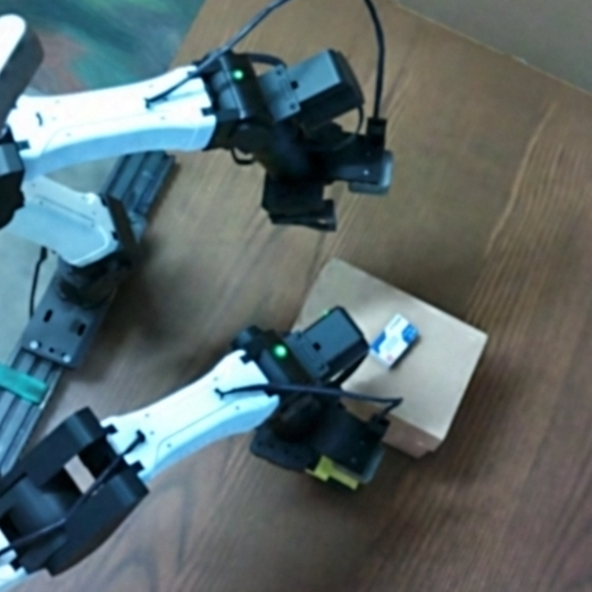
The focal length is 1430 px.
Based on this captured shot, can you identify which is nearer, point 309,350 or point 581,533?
point 309,350

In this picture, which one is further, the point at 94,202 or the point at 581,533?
the point at 581,533

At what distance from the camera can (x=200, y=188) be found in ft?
5.668

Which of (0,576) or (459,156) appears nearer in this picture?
(0,576)

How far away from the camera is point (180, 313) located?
5.462ft

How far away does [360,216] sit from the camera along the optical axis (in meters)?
1.752

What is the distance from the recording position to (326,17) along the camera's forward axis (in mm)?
1848

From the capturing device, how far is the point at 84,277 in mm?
1509

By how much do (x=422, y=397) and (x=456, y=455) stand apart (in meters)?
0.126

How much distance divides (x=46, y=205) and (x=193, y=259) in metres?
0.363

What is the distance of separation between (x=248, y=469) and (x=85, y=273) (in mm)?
297

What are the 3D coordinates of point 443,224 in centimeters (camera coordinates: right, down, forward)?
(18.3, -8.9, 176.9)

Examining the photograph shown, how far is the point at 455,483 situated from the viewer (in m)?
1.649

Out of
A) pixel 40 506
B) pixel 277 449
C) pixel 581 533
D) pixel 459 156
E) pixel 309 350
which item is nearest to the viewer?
pixel 40 506

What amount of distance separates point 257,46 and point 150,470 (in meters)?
0.769

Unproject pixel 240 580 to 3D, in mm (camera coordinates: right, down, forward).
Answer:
(-61, 309, 1565)

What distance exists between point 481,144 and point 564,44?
0.165m

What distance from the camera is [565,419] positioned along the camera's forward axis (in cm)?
170.2

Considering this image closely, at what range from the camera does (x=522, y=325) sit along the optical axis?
1.737 metres

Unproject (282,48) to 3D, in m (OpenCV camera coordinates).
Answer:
(-0.017, -0.316, 1.819)

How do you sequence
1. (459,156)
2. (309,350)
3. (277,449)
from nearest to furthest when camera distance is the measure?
(309,350)
(277,449)
(459,156)

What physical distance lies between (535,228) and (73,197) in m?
0.641

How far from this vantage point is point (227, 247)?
1706mm
